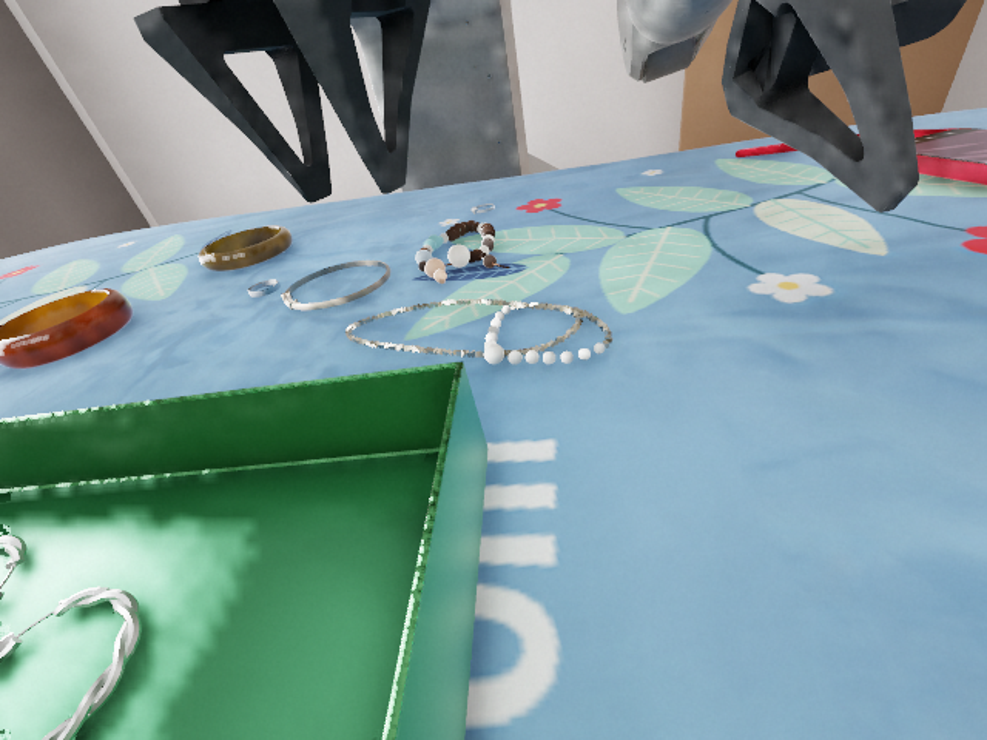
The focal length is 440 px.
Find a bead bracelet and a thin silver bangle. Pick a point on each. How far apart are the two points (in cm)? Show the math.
Bead bracelet: pixel (488, 232), depth ~ 29.9 cm
Thin silver bangle: pixel (298, 284), depth ~ 29.2 cm
Gap in the image plane ~ 13.2 cm
Depth gap = 29.9 - 29.2 = 0.7 cm
Total distance = sqrt(gap in the image plane**2 + depth gap**2) = sqrt(13.2**2 + 0.7**2) = 13.2 cm
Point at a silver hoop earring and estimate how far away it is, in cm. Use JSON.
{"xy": [99, 699], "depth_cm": 9.4}
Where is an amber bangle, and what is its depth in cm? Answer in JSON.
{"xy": [73, 327], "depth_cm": 25.6}
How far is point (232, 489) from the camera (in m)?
0.141
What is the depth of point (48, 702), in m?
0.098
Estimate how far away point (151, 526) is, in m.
0.135
